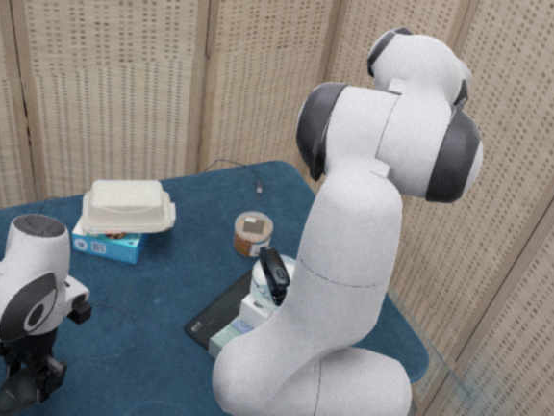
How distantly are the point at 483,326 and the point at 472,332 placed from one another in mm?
50

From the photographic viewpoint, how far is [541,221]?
4.688 ft

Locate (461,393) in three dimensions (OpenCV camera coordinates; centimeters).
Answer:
(52.5, 52.7, 180.9)

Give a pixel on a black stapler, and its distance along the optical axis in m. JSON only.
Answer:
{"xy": [281, 282], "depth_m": 1.142}

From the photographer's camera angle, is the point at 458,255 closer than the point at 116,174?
Yes

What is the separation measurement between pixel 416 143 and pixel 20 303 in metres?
0.535

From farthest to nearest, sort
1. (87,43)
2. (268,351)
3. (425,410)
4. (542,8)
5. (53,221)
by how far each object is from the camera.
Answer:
(425,410) > (87,43) > (542,8) > (53,221) > (268,351)

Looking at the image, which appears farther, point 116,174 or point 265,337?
point 116,174

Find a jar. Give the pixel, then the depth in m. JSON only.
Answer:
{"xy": [245, 249], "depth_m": 1.433}

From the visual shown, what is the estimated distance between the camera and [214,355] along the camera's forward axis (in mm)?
1231

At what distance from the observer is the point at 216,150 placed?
84.23 inches

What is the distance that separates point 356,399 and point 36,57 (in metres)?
1.373

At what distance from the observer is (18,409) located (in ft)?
3.405

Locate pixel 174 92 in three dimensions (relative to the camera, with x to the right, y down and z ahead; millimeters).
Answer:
(-306, -343, 1915)

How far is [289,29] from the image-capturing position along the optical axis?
6.505 feet

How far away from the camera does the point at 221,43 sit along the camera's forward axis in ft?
6.106

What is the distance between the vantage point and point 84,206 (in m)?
1.378

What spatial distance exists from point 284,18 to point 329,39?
8.65 inches

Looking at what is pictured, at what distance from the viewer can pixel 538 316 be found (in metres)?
1.493

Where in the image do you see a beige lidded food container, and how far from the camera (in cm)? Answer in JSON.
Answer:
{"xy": [104, 202], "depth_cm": 132.9}
